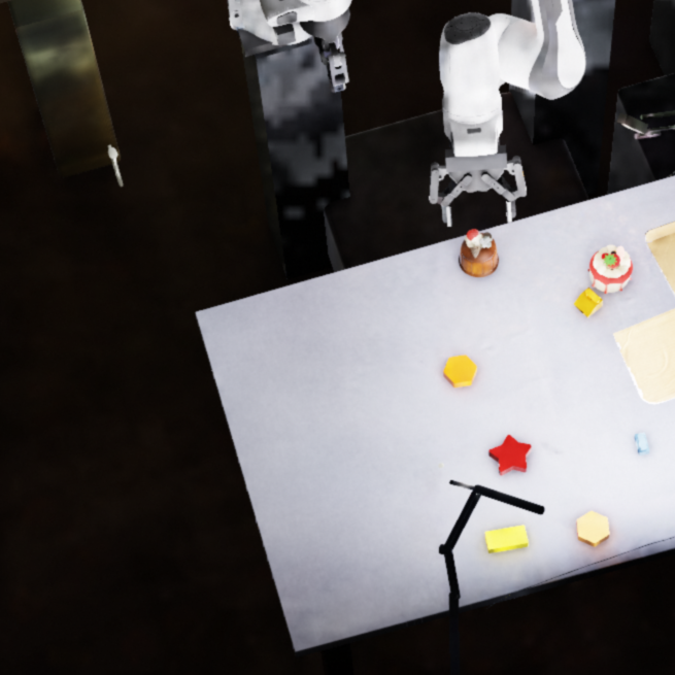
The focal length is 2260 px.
Estimate depth: the chocolate cake at <480, 246>.
(A) 1.91m
(B) 0.57m
(C) 1.04m
(D) 3.51m
Answer: (D)
In this image, is the hexagon at <594, 532> over 1m away from the camera?
(A) No
(B) Yes
Answer: (B)
I'd like the distance from the camera to the yellow block at <505, 543>.
(A) 3.31m
(B) 6.19m
(C) 1.77m
(D) 11.57m
Answer: (A)
